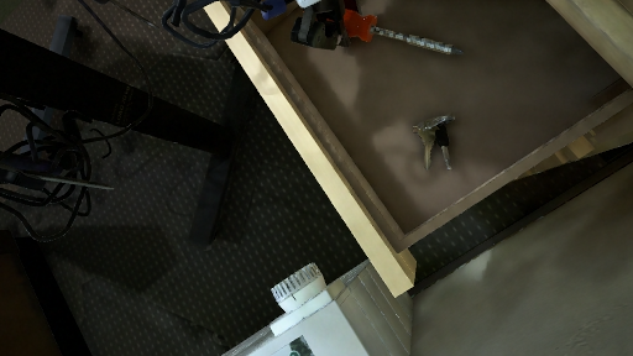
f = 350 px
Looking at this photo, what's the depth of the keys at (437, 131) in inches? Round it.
15 inches
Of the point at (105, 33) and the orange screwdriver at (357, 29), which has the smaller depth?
the orange screwdriver at (357, 29)
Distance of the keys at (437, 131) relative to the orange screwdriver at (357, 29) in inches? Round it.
6 inches
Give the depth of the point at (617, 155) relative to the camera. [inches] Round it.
32 inches
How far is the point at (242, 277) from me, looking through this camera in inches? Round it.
41 inches
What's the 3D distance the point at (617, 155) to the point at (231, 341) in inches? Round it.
44 inches
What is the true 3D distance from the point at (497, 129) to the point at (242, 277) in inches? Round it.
34 inches
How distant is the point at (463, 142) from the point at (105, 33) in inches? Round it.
55 inches
